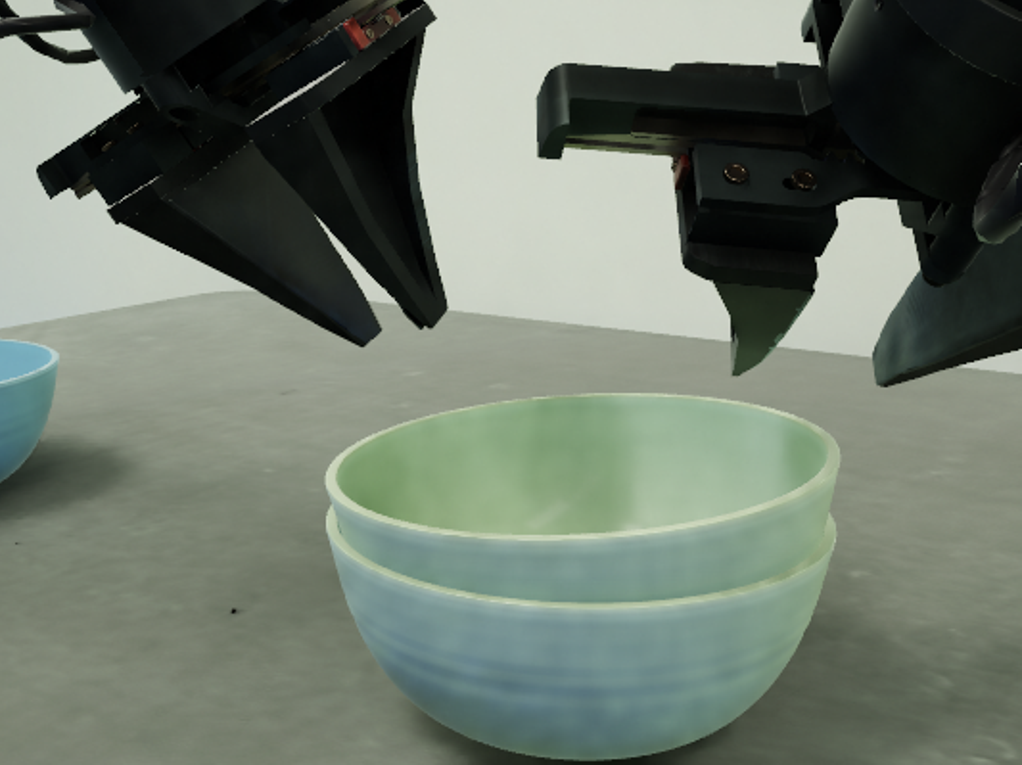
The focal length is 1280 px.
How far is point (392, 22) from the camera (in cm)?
32.5
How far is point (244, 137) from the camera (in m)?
0.381
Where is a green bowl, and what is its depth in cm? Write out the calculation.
Pixel: (583, 710)
Edges: (358, 632), (801, 637)
Size in the image = √((801 − 358)² + (637 − 632)²) = 443 px
Real size ≈ 10.7 cm
Distance = focal length × real size / size in the image = 1280 × 10.7 / 443 = 30.9 cm
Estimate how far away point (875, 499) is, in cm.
52.5
